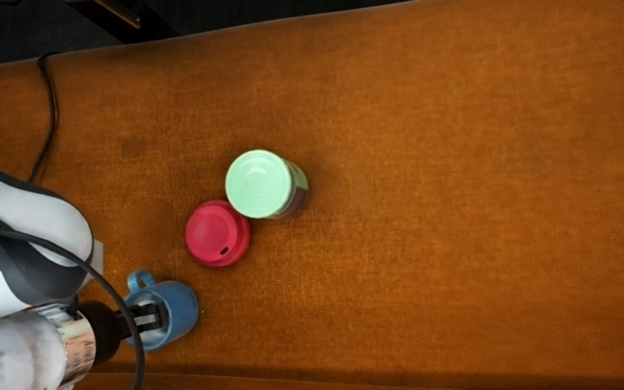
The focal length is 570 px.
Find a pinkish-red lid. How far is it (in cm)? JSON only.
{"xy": [223, 242], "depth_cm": 79.8}
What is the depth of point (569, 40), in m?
0.744
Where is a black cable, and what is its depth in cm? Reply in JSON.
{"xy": [52, 114], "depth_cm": 92.8}
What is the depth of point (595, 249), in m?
0.709
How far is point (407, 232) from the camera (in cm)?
76.9
